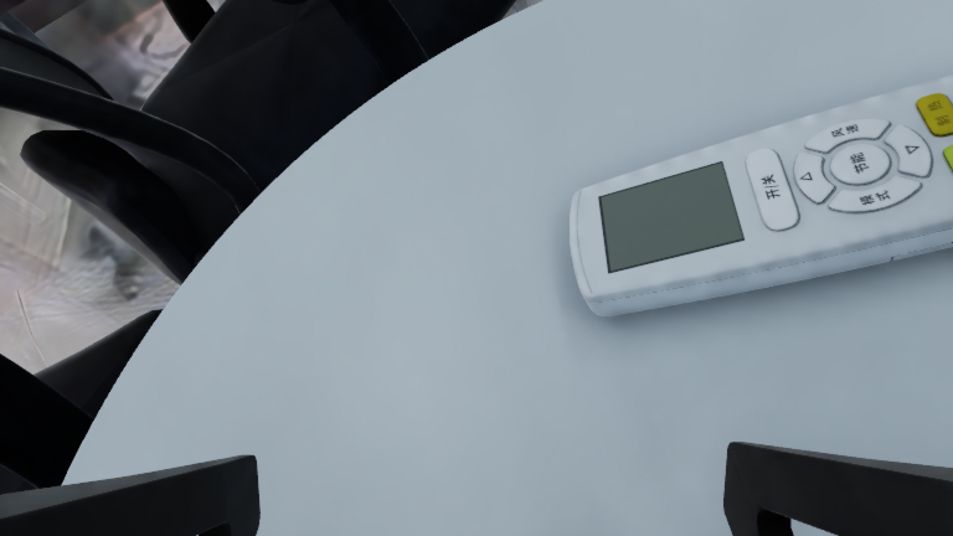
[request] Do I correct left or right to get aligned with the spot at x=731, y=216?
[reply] Right.
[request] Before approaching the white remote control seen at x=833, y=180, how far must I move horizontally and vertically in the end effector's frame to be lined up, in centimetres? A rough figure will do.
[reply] Right 10 centimetres and up 5 centimetres.
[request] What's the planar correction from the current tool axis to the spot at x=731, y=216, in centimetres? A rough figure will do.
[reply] Right 7 centimetres and up 4 centimetres.
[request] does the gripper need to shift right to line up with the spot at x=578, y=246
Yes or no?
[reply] Yes.
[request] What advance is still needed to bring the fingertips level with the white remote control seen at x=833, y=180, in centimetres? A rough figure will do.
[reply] 8 centimetres.
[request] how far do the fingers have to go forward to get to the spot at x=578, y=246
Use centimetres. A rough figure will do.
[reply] 10 centimetres.
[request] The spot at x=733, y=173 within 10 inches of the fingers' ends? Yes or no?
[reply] Yes.
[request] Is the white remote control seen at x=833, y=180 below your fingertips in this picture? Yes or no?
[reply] No.
